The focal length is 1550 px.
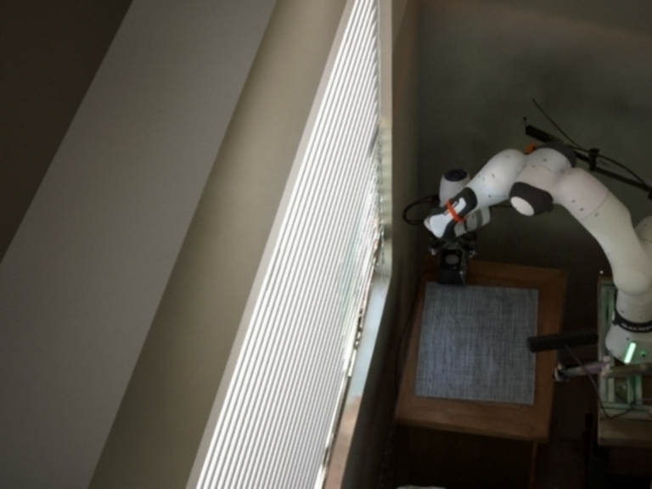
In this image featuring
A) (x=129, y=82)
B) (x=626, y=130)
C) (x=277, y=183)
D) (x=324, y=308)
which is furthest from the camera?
(x=626, y=130)

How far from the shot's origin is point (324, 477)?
3.86 metres

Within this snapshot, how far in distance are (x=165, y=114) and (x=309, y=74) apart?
0.952 feet

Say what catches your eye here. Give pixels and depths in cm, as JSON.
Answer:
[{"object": "grey placemat", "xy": [486, 357], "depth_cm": 439.2}, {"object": "small black box", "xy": [448, 268], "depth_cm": 456.4}]

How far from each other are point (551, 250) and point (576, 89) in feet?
2.14

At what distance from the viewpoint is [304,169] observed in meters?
3.12

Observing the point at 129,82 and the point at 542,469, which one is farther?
the point at 542,469

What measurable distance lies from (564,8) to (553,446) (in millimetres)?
1463

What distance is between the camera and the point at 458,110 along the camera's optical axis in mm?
4624

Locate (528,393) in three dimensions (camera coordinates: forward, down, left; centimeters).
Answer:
(428.7, 41.3, -56.1)

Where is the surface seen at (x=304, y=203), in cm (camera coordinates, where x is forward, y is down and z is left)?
(318.9, -8.5, 4.5)

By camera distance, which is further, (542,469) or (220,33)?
(542,469)

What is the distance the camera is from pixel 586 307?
5084 mm

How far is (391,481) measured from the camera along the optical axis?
4880 millimetres

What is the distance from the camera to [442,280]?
4.59 m

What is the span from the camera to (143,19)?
3.16 metres

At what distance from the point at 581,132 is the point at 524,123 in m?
0.27

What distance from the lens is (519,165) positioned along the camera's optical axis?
4007 mm
